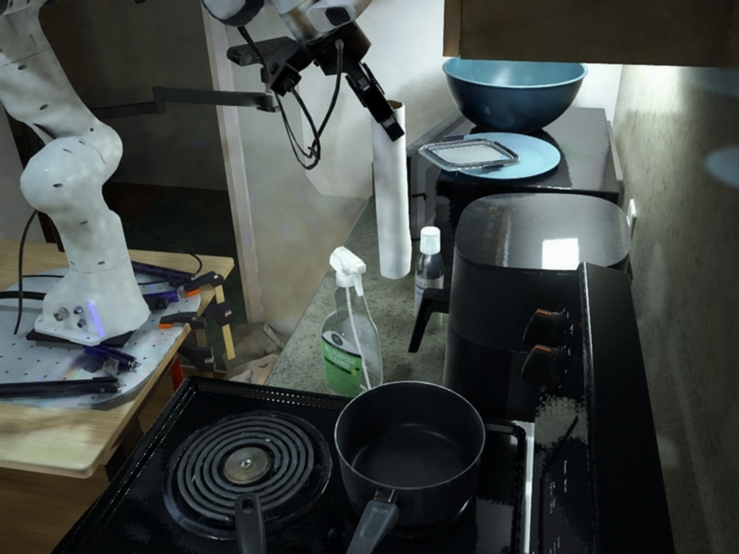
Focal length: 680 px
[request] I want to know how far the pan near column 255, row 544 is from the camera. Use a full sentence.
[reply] From the lens, the pan near column 255, row 544 is about 738 mm away.
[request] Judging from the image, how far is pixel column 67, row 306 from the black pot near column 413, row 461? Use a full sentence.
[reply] As the crow flies, pixel column 67, row 306 to the black pot near column 413, row 461 is 772 mm.
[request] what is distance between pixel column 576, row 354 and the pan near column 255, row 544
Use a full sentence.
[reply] The real-world distance between pixel column 576, row 354 and the pan near column 255, row 544 is approximately 405 mm.
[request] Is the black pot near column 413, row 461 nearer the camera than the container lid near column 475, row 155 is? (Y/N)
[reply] Y
